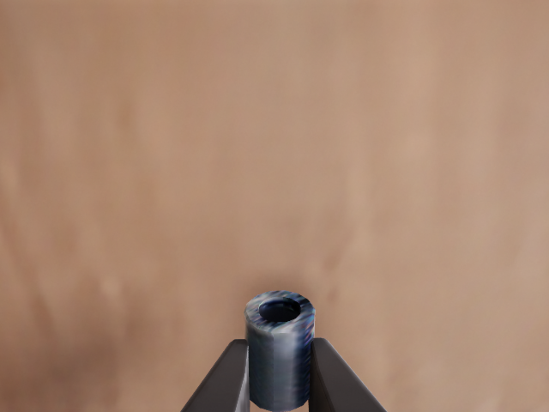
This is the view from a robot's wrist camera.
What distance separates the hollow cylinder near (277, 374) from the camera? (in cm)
10.6
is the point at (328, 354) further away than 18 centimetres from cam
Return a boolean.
false
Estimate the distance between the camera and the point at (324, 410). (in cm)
8.6
